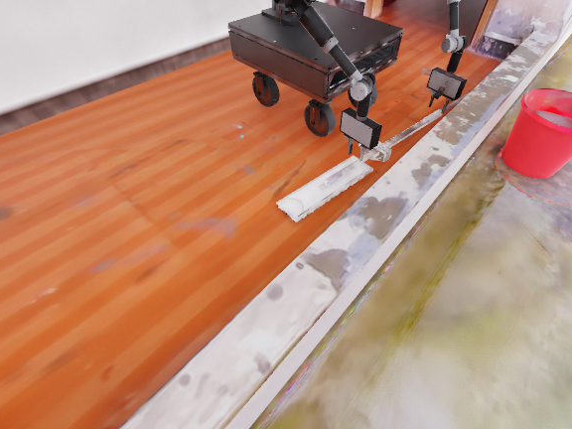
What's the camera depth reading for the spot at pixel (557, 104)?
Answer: Looks like 1.153 m.
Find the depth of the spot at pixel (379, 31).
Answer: Estimated at 1.212 m.
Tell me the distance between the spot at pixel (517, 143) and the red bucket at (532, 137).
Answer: They're about 0.070 m apart.
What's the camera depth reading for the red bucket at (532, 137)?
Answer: It's 1.069 m away.
